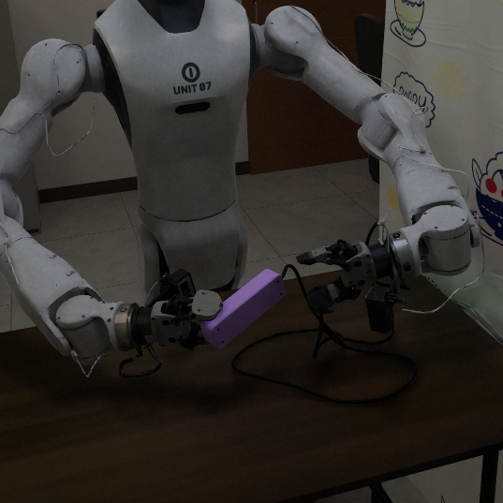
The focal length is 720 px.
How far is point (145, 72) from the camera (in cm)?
135.1
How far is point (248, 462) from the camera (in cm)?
108.2
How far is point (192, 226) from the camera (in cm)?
154.2
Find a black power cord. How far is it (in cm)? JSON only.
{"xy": [330, 332], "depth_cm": 129.6}
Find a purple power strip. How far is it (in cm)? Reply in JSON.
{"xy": [225, 324], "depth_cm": 114.6}
